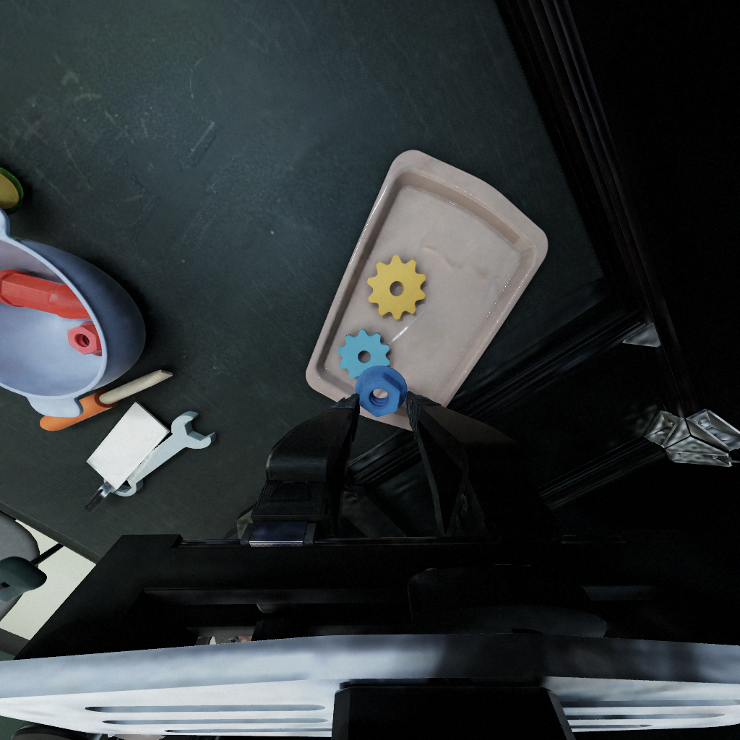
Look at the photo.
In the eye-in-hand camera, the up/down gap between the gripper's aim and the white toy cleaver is 4.9 inches down.
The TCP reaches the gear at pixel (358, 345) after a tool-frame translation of 0.8 inches left, 0.3 inches up and 3.0 inches forward.
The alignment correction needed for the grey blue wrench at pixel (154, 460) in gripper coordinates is 10.2 inches left and 5.0 inches down.
